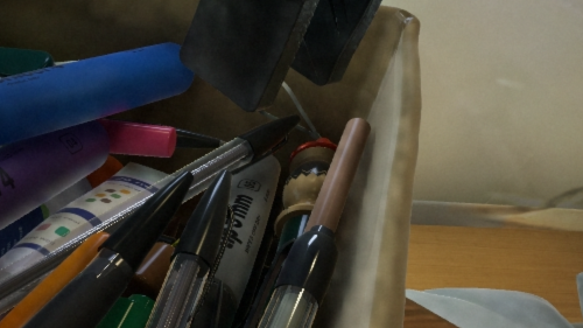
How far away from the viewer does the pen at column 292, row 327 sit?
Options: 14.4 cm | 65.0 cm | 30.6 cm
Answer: 14.4 cm
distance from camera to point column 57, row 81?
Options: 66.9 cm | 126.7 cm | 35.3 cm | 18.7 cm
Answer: 18.7 cm
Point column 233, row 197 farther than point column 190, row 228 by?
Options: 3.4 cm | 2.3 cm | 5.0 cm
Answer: 5.0 cm
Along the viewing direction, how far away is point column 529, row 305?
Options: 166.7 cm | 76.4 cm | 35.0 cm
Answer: 76.4 cm
